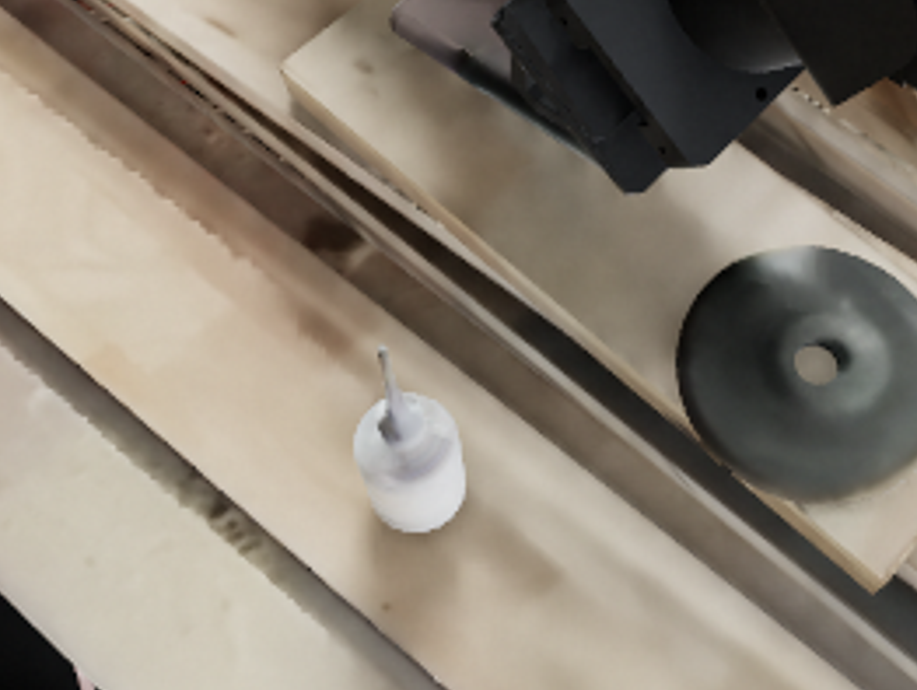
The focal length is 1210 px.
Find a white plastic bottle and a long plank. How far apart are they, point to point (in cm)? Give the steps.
White plastic bottle: at (418, 474), depth ~ 45.0 cm
Long plank: at (267, 330), depth ~ 54.7 cm
Offset in the image plane ~ 9.7 cm
Depth offset = 54.7 - 45.0 = 9.7 cm
Distance = sqrt(offset in the image plane**2 + depth offset**2) = sqrt(9.7**2 + 9.7**2) = 13.7 cm
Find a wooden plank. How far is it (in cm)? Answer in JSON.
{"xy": [470, 166], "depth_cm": 48.5}
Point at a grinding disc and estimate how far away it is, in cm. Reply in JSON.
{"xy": [866, 309], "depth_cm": 46.3}
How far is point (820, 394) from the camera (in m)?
0.443
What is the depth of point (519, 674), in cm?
48.8
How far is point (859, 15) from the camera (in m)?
0.259
